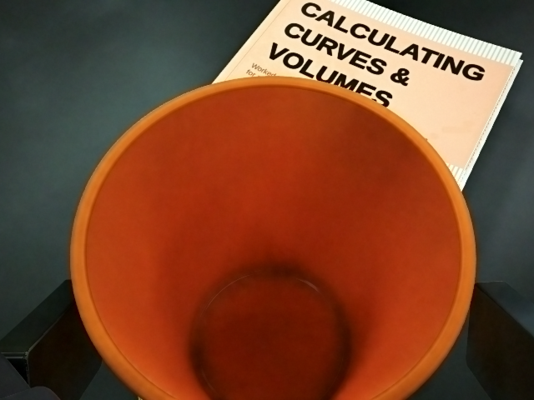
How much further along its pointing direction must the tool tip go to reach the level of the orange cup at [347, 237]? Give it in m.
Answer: 0.019 m.
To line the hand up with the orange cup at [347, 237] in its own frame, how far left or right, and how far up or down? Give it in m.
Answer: Right by 0.019 m, then up by 0.011 m.
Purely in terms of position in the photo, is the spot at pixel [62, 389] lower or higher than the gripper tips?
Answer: Lower.
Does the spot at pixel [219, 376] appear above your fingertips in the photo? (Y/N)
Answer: N.
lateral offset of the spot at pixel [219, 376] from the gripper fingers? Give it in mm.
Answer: Left by 18 mm.
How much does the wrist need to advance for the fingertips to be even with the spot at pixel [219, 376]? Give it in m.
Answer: 0.022 m.
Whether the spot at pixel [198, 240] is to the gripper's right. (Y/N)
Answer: N.
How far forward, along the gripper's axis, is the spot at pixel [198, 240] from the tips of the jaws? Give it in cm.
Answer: 2.1 cm.
